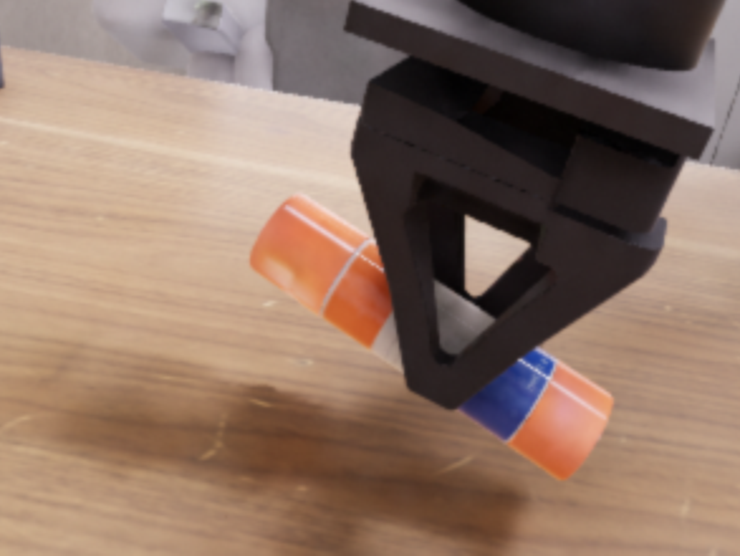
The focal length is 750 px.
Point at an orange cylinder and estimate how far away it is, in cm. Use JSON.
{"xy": [306, 264], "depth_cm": 20.6}
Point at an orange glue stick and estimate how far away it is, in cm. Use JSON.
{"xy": [549, 430], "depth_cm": 19.3}
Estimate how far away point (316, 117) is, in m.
0.46
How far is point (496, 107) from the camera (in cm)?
20.1
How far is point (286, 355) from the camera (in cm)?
26.4
